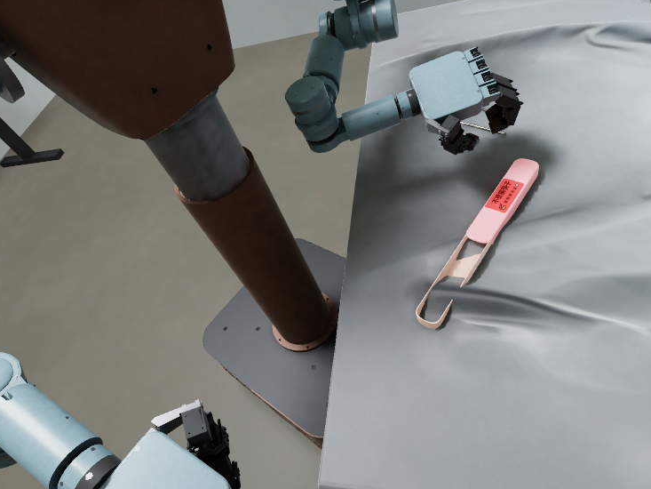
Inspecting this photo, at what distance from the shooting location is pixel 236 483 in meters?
0.411

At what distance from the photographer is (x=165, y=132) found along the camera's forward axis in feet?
2.066

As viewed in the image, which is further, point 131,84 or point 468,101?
point 468,101

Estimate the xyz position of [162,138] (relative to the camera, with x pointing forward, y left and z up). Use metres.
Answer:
(0.638, 0.244, 0.159)

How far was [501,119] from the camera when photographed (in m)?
0.720

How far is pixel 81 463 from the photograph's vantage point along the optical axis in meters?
0.330

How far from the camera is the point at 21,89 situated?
472 millimetres

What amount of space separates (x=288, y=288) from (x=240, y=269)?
12.7cm

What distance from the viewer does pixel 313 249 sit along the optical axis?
4.512 ft

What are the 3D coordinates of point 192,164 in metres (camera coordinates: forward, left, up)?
(0.680, 0.213, 0.127)

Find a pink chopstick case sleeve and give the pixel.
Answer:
(490,222)

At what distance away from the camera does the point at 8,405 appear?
351 millimetres

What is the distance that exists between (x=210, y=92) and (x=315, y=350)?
0.753 meters

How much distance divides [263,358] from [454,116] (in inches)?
32.35

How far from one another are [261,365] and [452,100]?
2.759 feet

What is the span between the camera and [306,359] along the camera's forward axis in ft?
3.753

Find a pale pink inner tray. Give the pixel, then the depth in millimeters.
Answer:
(466, 266), 659 millimeters

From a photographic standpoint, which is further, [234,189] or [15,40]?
[234,189]

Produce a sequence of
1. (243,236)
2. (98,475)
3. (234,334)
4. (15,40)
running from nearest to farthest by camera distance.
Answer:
(98,475) → (15,40) → (243,236) → (234,334)
